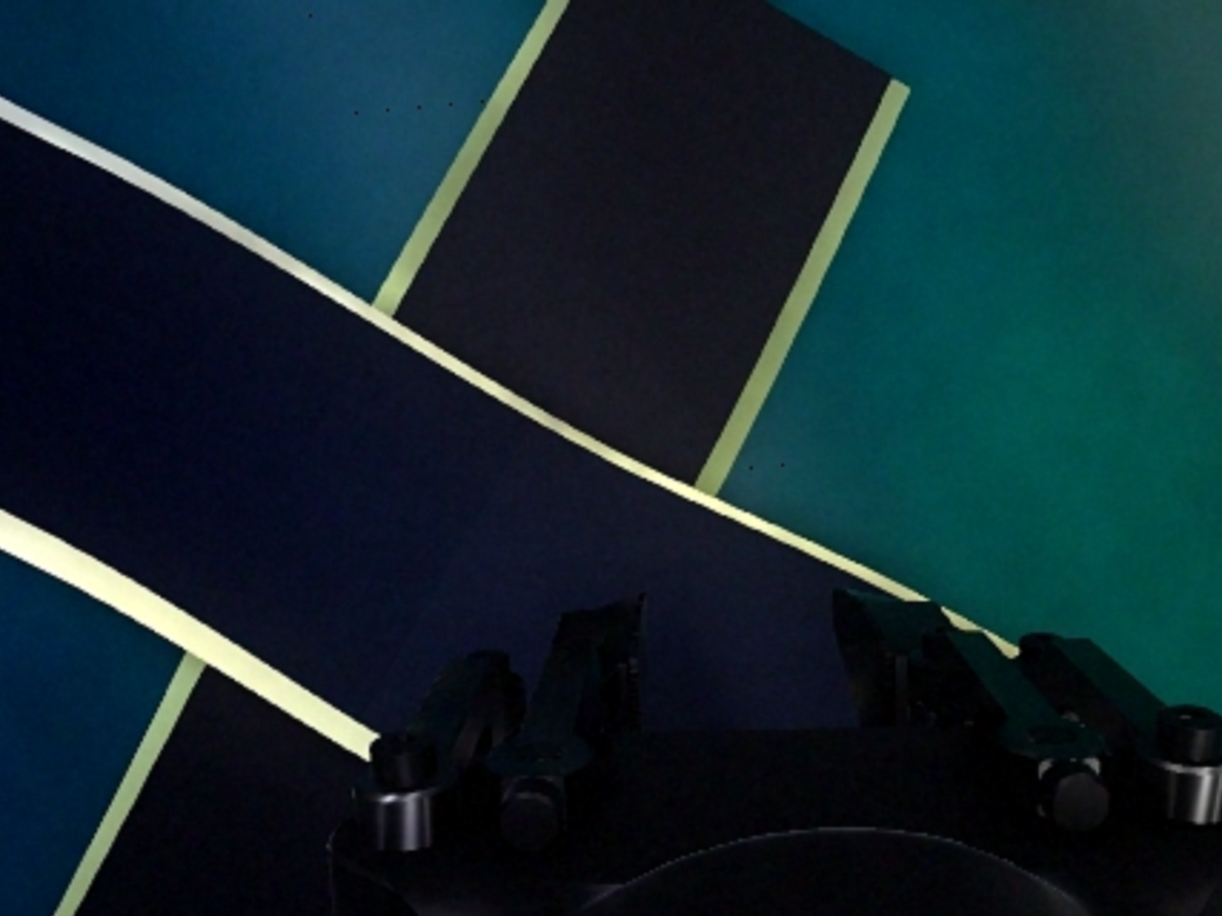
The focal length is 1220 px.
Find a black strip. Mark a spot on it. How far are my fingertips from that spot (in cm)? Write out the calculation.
Where the fingertips would meet: at (739, 606), depth ≈ 23.6 cm
Black strip: at (679, 170), depth ≈ 27.8 cm
Forward = object depth - fingertip depth = 27.8 - 23.6 = 4.2 cm
Right of the fingertips ≈ -1.3 cm
Down from the fingertips ≈ -9.6 cm
Distance = √(forward² + right² + down²) = √(4.2² + (-1.3)² + (-9.6)²) = 10.6 cm
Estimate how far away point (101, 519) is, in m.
0.271
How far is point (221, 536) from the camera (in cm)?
27.0
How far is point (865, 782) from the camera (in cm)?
13.0
